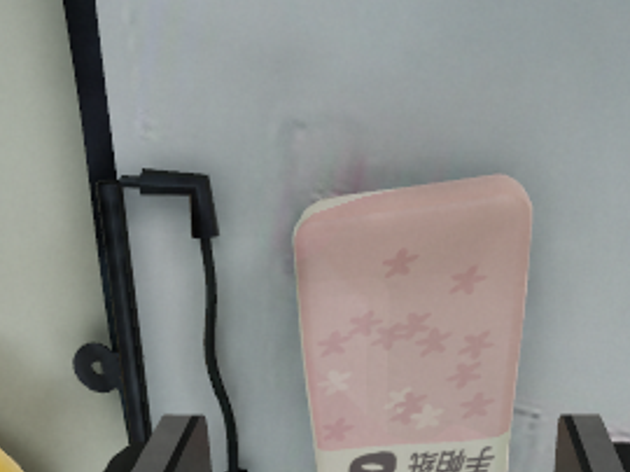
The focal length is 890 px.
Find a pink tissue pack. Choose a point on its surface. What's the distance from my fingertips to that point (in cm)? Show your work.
Where the fingertips would meet: pixel (382, 461), depth ≈ 16.1 cm
Pink tissue pack: pixel (460, 258), depth ≈ 19.5 cm
Forward = object depth - fingertip depth = 19.5 - 16.1 = 3.4 cm
Right of the fingertips ≈ 1.6 cm
Down from the fingertips ≈ -4.0 cm
Total distance = √(forward² + right² + down²) = √(3.4² + 1.6² + (-4.0)²) = 5.5 cm
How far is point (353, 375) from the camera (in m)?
0.205
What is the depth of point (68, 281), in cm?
23.1
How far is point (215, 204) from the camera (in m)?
0.217
